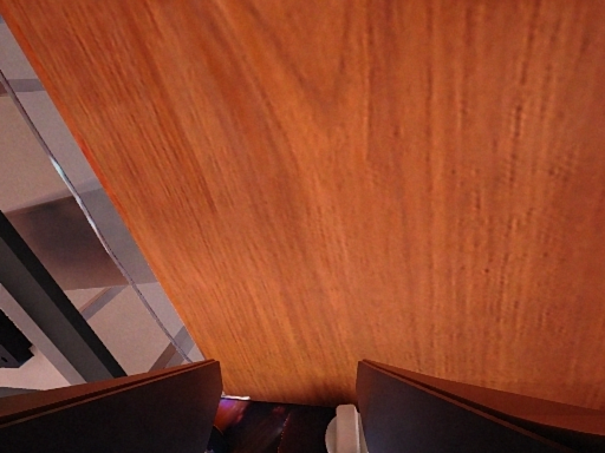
the surface at <141, 334> depth from viewpoint (mm) = 1506
the surface at <8, 372> vs the surface at <350, 429> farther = surface at <8, 372>
more distant of the surface at <13, 125> / the surface at <34, 347> = surface at <13, 125>
the surface at <32, 266> observed depth (mm) = 206
the surface at <318, 452> depth from viewpoint (mm) = 157
